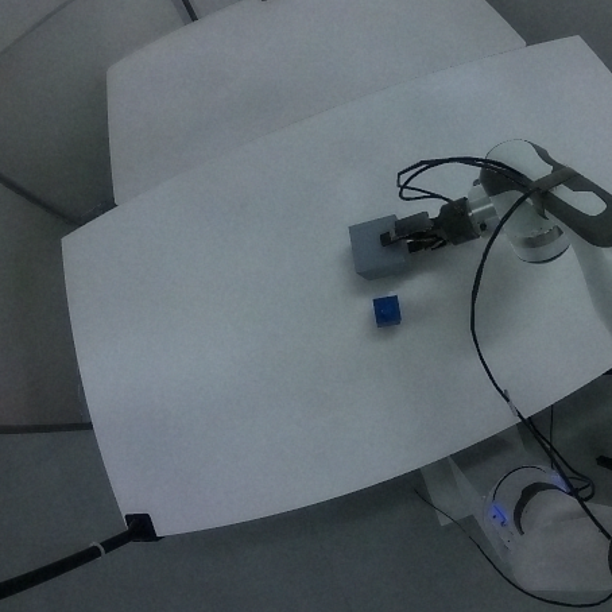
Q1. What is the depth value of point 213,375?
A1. It's 80.4 centimetres away.

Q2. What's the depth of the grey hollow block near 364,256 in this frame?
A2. Around 69.7 centimetres.

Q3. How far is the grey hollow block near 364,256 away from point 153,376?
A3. My estimate is 52.4 centimetres.

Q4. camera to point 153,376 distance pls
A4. Estimated at 83.1 centimetres.

